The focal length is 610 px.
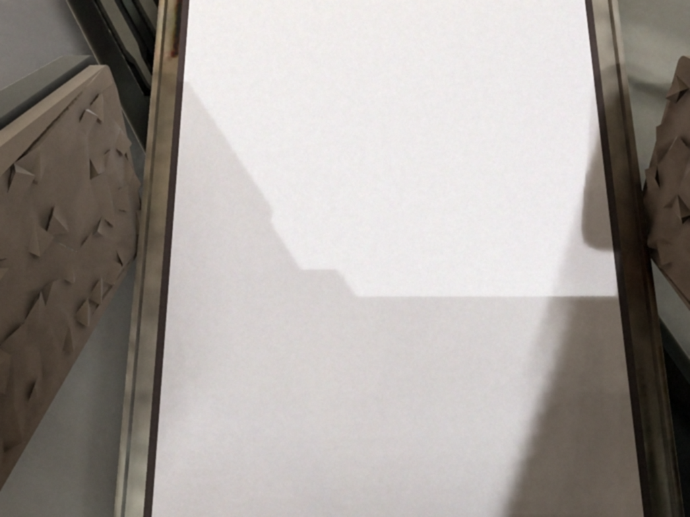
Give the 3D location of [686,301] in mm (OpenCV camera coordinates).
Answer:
(40, 5, 70)

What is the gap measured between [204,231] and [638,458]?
6.2cm

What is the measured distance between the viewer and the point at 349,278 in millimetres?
80

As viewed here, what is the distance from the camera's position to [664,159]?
0.08 m

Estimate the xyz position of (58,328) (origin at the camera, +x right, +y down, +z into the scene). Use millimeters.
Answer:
(-29, 7, 61)

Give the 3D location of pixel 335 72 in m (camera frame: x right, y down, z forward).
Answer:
(-0.001, -0.027, 0.088)

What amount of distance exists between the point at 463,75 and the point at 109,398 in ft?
0.26

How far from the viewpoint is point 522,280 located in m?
0.08

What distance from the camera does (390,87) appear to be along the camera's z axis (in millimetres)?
87

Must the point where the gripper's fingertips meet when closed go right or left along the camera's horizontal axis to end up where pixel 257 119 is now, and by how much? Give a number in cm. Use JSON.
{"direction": "left", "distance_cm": 1.8}

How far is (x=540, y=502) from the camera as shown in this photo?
72 mm

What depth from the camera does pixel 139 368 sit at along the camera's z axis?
7.9 cm

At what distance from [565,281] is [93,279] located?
0.190 ft

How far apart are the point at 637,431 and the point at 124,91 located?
9.8 cm

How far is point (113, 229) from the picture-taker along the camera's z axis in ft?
0.25

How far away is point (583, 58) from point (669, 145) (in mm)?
20

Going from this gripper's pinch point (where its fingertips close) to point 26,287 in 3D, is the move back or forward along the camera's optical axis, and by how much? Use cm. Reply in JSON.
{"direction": "back", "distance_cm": 2.4}

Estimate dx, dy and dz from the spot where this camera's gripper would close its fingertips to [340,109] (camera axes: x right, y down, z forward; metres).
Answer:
(-0.006, -0.007, 0.006)

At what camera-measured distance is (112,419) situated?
10.7 centimetres

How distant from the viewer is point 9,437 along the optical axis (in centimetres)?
5.2

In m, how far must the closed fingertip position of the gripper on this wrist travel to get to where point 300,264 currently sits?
0.02
